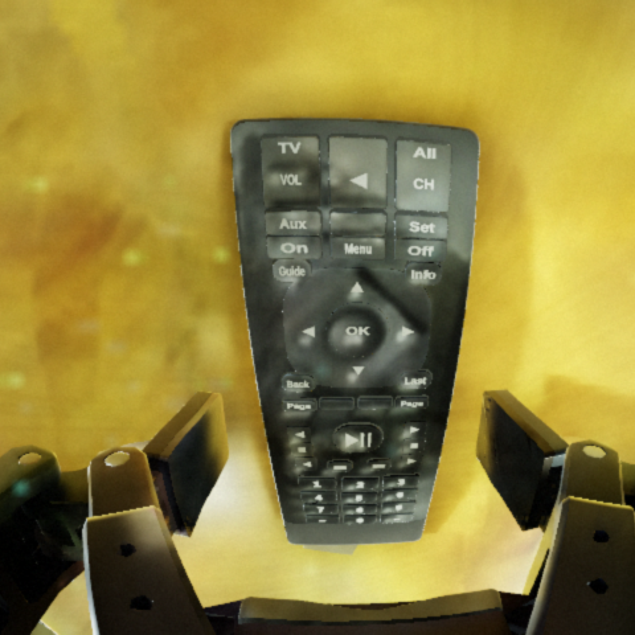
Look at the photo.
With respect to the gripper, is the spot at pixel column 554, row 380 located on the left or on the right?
right

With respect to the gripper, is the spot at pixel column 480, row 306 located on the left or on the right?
right

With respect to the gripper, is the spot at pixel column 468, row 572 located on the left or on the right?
right

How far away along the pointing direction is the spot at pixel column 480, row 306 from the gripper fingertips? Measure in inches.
around 0.8 inches

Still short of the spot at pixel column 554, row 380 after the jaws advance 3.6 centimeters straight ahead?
no

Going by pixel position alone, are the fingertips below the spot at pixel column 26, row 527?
no

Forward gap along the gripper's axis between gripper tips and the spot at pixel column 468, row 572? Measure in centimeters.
around 1.2 centimeters

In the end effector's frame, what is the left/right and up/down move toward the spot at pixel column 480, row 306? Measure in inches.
right: 1.8 inches, then up: 1.2 inches

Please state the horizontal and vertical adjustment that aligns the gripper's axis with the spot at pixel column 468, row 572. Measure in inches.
right: 2.2 inches, then down: 3.6 inches

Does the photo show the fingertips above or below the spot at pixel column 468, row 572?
above

